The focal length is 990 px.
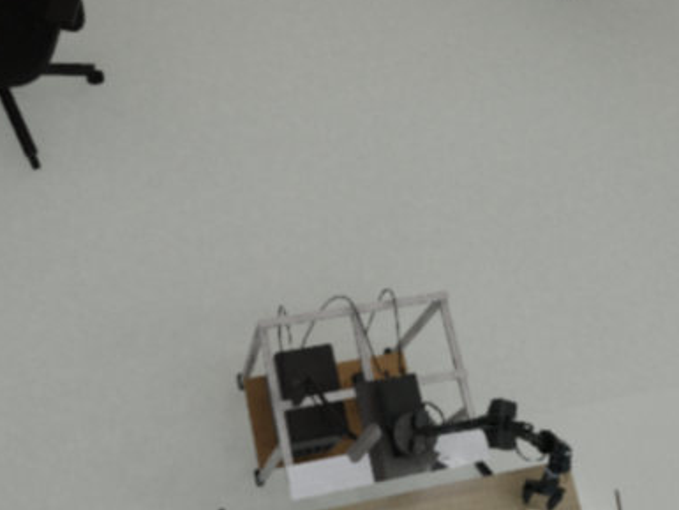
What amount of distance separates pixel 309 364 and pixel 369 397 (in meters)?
0.306

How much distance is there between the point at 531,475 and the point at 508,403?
414 mm

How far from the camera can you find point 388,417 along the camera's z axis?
2.369 meters

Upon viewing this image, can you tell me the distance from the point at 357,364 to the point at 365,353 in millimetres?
537

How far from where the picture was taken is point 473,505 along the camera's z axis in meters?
2.387

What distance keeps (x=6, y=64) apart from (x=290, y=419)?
1284 mm

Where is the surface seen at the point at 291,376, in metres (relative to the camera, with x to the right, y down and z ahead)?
(-0.128, 0.328, 2.678)

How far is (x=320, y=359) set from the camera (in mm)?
2708

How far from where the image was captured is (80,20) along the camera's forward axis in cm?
291.8

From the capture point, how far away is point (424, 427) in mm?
2264

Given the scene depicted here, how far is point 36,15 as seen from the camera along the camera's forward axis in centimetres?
291.8

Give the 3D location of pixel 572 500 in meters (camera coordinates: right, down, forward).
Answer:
(0.576, 0.607, 2.432)

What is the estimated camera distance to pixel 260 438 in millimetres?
2907

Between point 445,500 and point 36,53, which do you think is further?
point 36,53

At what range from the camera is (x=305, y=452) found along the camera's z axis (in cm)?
283.2

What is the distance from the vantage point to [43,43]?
289.1 centimetres

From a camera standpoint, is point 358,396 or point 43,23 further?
point 43,23

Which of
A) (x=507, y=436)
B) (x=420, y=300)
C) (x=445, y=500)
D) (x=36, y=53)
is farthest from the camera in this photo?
(x=36, y=53)

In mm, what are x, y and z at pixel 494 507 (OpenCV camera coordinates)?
(377, 613, 2394)

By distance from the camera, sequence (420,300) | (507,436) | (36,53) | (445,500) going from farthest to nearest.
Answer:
(36,53) > (420,300) > (445,500) > (507,436)

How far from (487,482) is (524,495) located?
0.361ft

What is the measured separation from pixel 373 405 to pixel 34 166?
147.2 cm
